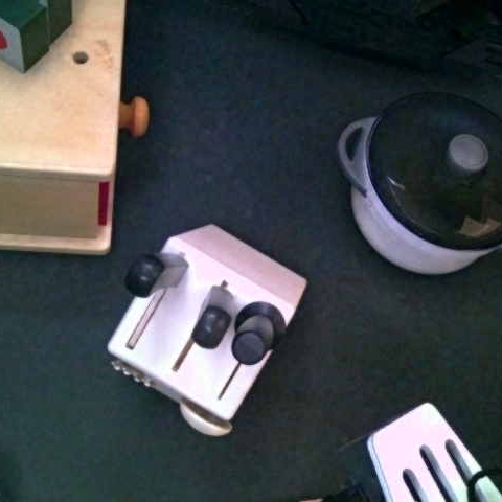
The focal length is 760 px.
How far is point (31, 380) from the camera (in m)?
0.457
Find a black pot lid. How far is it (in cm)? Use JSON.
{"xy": [465, 159], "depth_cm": 48.2}
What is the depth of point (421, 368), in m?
0.513
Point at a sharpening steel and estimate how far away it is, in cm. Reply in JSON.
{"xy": [260, 336], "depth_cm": 30.9}
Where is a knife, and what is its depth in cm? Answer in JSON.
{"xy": [172, 272], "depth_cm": 33.1}
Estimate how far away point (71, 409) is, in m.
0.455
